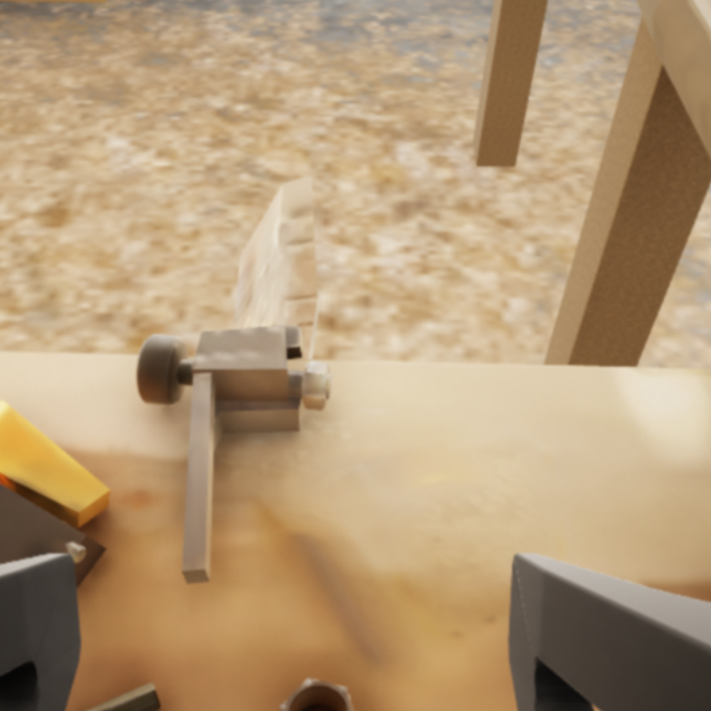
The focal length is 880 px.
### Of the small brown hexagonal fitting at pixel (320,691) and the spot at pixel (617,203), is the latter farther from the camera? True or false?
true

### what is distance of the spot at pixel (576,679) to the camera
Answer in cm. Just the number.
8.0

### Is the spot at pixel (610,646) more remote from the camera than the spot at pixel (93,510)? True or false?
false

